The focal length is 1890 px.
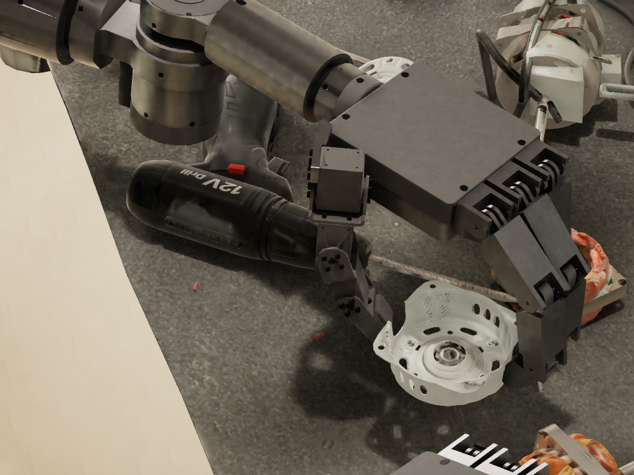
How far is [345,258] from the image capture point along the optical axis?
3.851 ft

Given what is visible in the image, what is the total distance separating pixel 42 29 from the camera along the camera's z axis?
1.299 meters

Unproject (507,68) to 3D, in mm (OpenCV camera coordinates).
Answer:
(144, -128, 1435)

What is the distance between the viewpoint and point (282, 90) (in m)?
1.224

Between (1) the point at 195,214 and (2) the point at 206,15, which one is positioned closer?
(2) the point at 206,15

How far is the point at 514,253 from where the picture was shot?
1.133 m

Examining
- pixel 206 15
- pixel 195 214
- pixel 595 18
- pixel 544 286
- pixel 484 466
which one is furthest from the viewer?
pixel 595 18

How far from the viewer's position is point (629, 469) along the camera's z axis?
1200mm

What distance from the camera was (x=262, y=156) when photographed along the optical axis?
1420 mm

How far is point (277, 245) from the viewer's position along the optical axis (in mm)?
1356

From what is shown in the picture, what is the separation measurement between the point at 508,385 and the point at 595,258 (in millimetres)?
171

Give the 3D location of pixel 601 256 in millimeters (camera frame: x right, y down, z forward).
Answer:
(199, 14, 1326)

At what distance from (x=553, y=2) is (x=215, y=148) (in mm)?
280

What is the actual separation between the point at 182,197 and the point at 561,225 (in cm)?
32.8

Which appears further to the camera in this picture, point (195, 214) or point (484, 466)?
point (195, 214)

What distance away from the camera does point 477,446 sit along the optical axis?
1058 millimetres

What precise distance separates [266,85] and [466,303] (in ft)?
0.632
